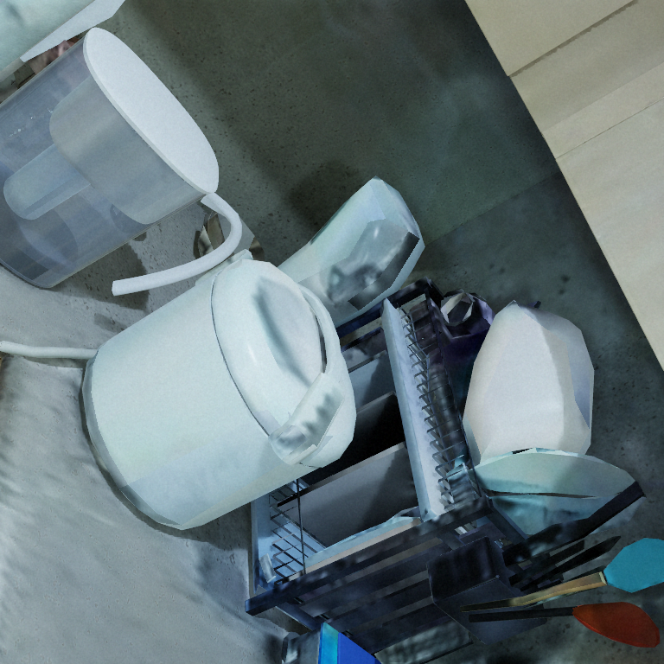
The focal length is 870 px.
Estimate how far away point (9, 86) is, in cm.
117.7
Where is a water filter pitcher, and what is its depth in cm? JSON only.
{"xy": [70, 194], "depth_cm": 92.9}
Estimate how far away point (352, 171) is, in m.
1.549
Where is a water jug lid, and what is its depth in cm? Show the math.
Location: (165, 126)
Edge pixels: (85, 35), (217, 184)
Span in the image = √((217 − 85)² + (184 − 35)²) = 199 px
Real span ≈ 20.8 cm
Distance = focal length × real span ÷ span in the image = 870 × 20.8 ÷ 199 = 90.9 cm
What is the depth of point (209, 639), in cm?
100.2
